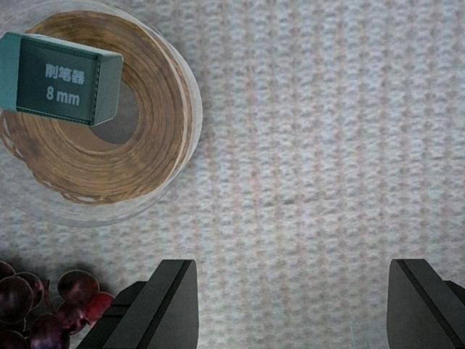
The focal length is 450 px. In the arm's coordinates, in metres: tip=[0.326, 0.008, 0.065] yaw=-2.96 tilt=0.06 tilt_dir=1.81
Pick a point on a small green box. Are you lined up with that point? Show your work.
Small green box: pixel (51, 81)
Where the gripper would land: (283, 160)
Gap right in the picture ≈ -0.073 m
Gap up in the picture ≈ 0.047 m
Picture right, in the arm's axes = (cos(yaw), sin(yaw)) = (cos(-2.96), sin(-2.96)) = (-0.984, -0.181)
Picture up, in the arm's axes = (-sin(yaw), cos(yaw)) = (0.181, -0.984)
Move = gap right × picture right + gap up × picture up = -0.073 × (-0.984, -0.181) + 0.047 × (0.181, -0.984) = (0.080, -0.033) m
Target = tip + move = (0.326, 0.008) + (0.080, -0.033) = (0.406, -0.025) m
Distance to move = √(0.080² + (-0.033)²) = 0.087 m
Lined up (within 0.02 m)? 0.087 ≥ 0.02, so no
